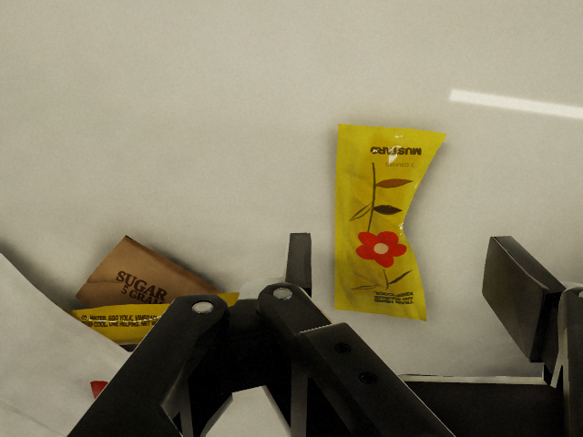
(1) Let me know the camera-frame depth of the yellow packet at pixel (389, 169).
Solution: 18.3 centimetres
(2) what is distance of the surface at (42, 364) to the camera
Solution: 21.6 centimetres
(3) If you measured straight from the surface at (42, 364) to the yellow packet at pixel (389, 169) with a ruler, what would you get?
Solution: 16.6 centimetres
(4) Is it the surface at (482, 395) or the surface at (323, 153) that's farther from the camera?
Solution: the surface at (323, 153)
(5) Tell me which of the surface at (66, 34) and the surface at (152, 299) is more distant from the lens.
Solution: the surface at (152, 299)
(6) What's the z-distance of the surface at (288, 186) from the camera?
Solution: 19.4 centimetres
